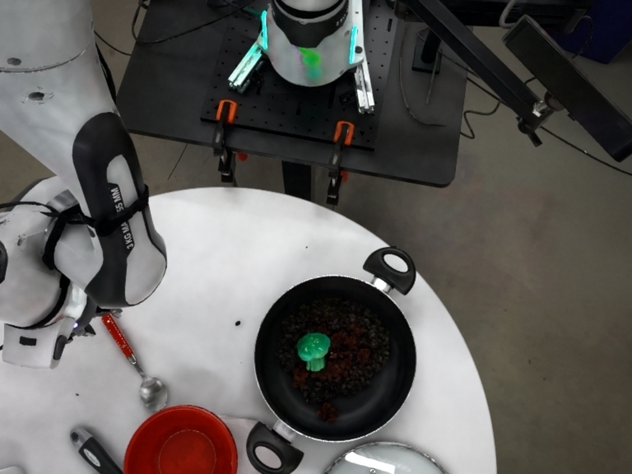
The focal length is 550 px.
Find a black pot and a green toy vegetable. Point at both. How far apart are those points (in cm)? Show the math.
Black pot: pixel (286, 406), depth ≈ 88.3 cm
Green toy vegetable: pixel (319, 346), depth ≈ 86.5 cm
Offset in the image plane ≈ 11.4 cm
Depth offset = 88.3 - 86.5 = 1.8 cm
Distance = √(offset in the image plane² + depth offset²) = √(11.4² + 1.8²) = 11.5 cm
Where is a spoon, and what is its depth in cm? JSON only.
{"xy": [152, 397], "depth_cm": 89.0}
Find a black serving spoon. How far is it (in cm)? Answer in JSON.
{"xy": [90, 455], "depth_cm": 84.2}
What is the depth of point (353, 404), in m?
0.892
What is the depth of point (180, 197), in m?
1.003
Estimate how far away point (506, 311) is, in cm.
168.1
